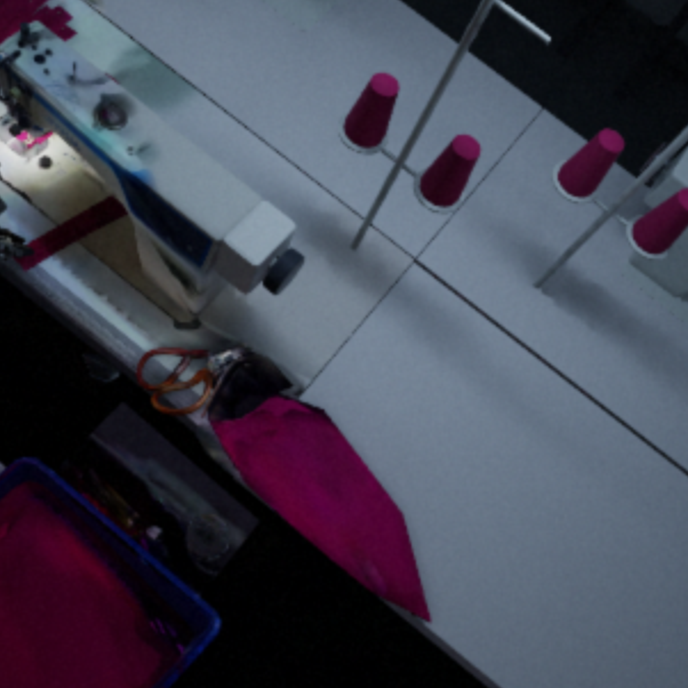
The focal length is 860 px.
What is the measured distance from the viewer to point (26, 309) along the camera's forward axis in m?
2.080

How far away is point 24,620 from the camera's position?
134.9 cm

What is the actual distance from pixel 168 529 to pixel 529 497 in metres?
0.656

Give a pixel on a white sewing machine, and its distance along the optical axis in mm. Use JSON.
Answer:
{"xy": [216, 220], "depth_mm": 1251}

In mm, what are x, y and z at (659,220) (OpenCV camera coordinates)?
(489, -192, 1357)

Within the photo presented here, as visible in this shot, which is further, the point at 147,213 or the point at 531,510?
the point at 531,510

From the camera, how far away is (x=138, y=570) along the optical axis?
4.797 ft

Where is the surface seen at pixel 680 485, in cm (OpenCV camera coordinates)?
(59.9, 25.3, 156.0)

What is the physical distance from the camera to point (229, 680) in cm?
193.1

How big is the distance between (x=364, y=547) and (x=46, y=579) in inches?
20.59

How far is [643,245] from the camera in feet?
4.582

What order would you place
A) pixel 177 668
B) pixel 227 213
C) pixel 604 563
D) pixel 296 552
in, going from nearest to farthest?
pixel 227 213, pixel 177 668, pixel 604 563, pixel 296 552

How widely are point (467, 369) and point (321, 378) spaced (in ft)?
0.892

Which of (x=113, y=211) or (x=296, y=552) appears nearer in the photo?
(x=113, y=211)

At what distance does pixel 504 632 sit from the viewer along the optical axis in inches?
53.52

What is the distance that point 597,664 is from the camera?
1380 millimetres

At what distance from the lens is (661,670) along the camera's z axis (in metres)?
1.404

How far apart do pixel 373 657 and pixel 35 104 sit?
143.6 cm
